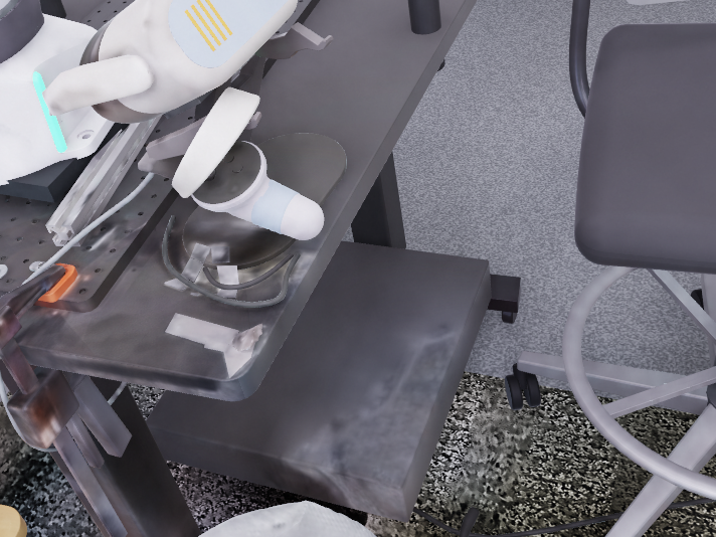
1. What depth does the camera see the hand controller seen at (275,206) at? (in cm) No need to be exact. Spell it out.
Sixty-seven centimetres
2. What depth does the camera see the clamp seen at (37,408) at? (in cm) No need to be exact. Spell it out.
Seventy centimetres
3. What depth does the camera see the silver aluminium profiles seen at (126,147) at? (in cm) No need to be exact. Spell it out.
Eighty-three centimetres
